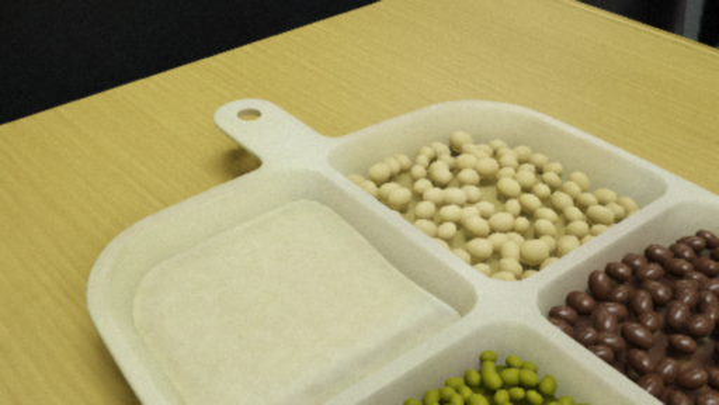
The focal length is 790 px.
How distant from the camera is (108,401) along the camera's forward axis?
7.16 inches

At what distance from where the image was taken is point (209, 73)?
31.9 centimetres

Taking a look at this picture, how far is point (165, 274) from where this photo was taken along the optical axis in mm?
201

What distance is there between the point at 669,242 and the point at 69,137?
19.9cm

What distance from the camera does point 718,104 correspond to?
0.311 meters

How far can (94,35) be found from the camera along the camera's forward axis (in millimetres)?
388

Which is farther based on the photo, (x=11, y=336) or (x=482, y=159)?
(x=482, y=159)

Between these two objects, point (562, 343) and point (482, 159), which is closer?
point (562, 343)

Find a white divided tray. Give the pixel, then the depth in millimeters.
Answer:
(110, 287), 186 millimeters

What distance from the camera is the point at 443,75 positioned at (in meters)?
0.325

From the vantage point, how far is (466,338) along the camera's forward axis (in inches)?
6.89

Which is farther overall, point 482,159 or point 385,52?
point 385,52

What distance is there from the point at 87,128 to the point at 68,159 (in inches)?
0.81

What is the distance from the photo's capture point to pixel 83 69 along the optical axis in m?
0.393

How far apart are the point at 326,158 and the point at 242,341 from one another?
0.070 m

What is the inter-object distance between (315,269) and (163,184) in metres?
0.075

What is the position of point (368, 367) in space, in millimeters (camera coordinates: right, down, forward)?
(2, 37, 177)

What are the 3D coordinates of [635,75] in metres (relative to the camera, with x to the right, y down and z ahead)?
(0.116, -0.053, 0.330)
